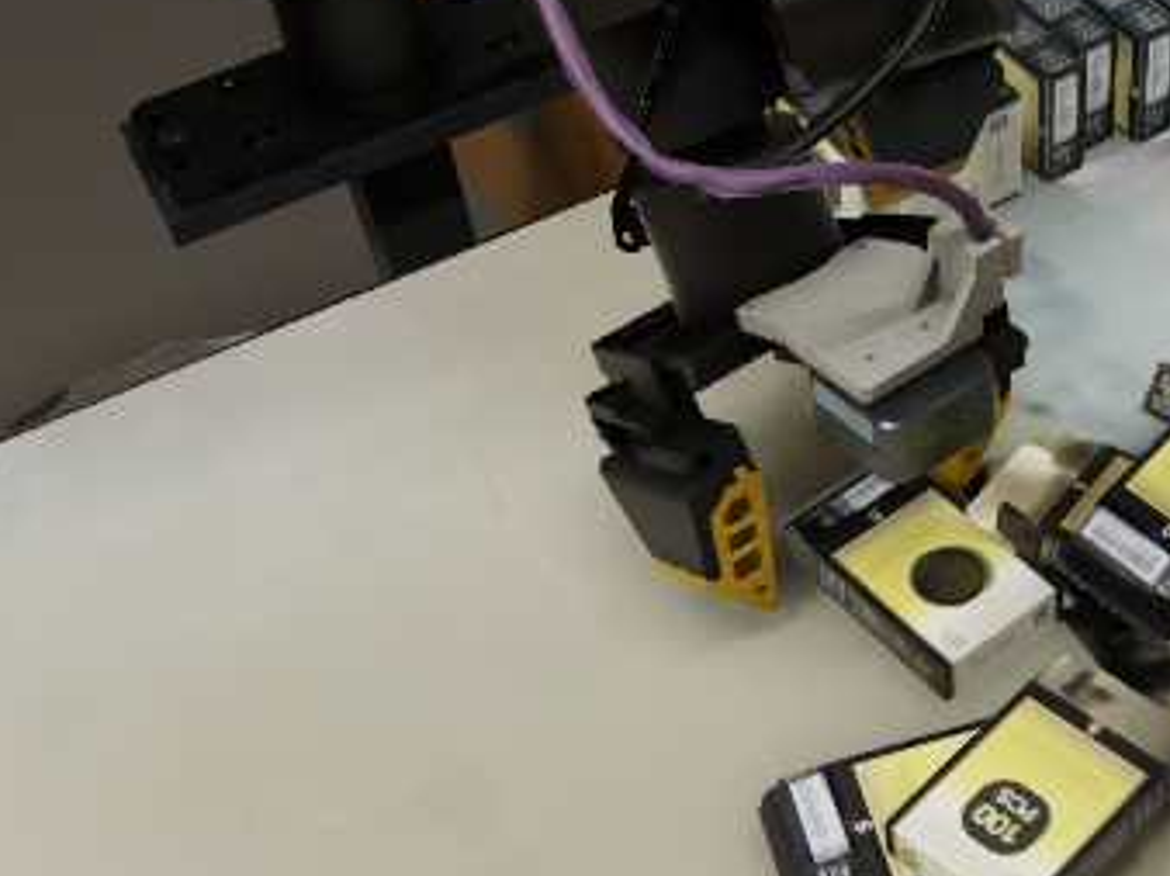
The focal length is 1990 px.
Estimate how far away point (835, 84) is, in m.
0.577
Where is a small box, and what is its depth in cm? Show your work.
Pixel: (887, 548)
Endpoints: (865, 629), (968, 516)
Apparent size = √((968 - 865)² + (629 - 516)²) = 153 px
Physical size ≈ 5.1 cm
Depth = focal length × physical size / apparent size = 1990 × 5.1 / 153 = 66.3 cm
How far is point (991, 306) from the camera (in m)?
0.559
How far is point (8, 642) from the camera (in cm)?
69.8
